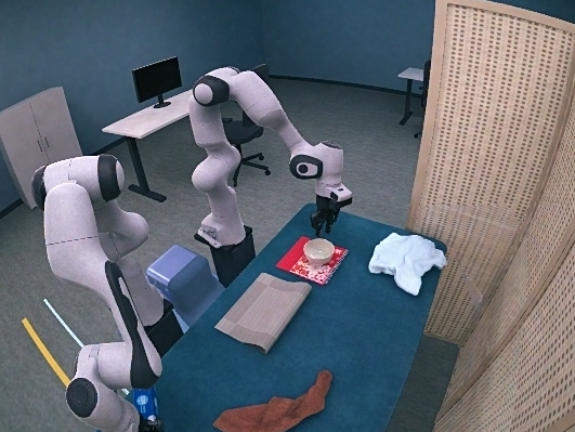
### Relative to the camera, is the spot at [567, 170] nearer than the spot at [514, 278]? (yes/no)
yes

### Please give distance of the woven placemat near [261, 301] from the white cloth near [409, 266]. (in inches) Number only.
22.3

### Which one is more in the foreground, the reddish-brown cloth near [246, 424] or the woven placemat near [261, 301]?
reddish-brown cloth

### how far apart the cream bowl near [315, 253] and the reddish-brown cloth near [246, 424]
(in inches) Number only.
28.2

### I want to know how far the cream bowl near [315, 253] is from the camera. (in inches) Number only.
51.6

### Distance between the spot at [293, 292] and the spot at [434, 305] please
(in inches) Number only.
35.8

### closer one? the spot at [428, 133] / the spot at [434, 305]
spot at [428, 133]

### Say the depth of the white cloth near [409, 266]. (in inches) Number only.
46.8

